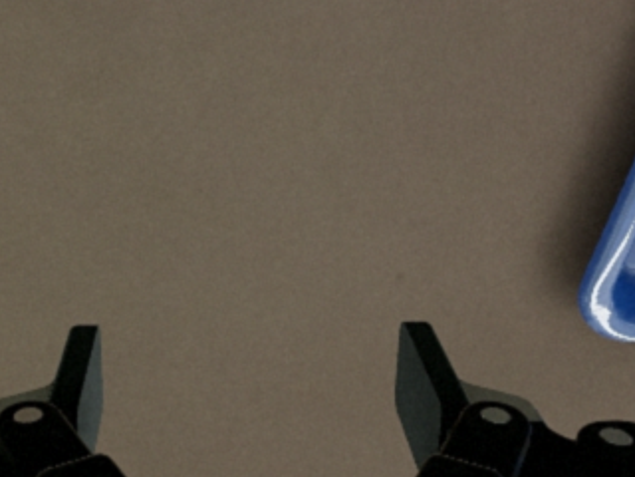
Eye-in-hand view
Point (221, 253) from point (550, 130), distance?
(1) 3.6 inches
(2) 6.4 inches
(2) 6.4 inches
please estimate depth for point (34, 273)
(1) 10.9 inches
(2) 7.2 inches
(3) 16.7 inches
(3) 16.7 inches
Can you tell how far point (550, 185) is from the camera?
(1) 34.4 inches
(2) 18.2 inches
(2) 18.2 inches
